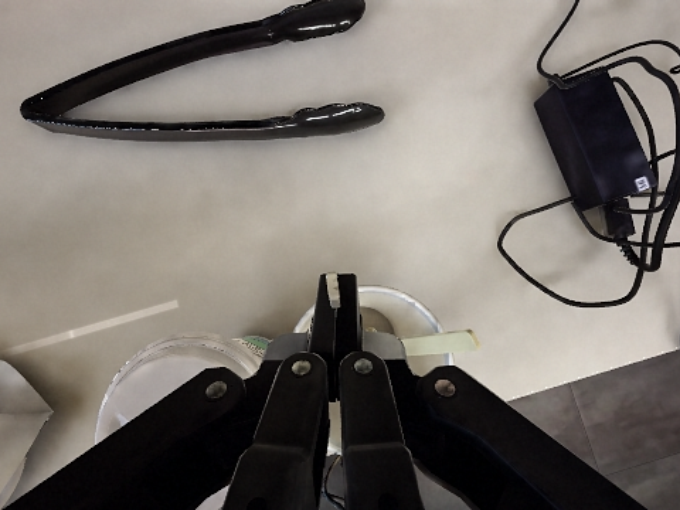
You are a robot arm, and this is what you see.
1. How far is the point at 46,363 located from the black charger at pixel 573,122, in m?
About 0.481 m.
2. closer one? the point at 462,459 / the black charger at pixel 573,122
The point at 462,459 sits closer.
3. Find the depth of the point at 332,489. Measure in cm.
Depth: 109.7 cm.
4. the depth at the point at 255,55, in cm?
Approximately 31.4 cm.
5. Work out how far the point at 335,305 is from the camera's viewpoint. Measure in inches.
The camera is 3.9 in from the point at 335,305.
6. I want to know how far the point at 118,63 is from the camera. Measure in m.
Around 0.292 m.
